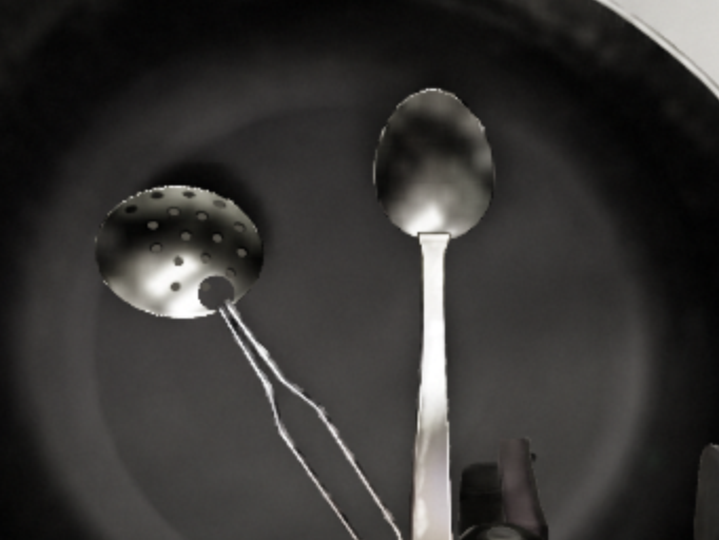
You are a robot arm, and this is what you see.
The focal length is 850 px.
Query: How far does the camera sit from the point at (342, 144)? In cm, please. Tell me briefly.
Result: The point at (342, 144) sits 26.8 centimeters from the camera.
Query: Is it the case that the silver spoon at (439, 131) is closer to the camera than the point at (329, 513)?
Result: yes
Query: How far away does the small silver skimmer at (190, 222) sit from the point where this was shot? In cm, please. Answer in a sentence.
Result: From where the picture was taken, the small silver skimmer at (190, 222) is about 26.9 centimeters away.
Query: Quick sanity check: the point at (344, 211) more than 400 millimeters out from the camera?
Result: no
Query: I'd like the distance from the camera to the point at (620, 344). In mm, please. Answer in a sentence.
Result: The distance from the camera to the point at (620, 344) is 273 millimeters.
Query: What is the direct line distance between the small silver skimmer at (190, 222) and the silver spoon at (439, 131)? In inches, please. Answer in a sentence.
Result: As the crow flies, the small silver skimmer at (190, 222) to the silver spoon at (439, 131) is 3.2 inches.
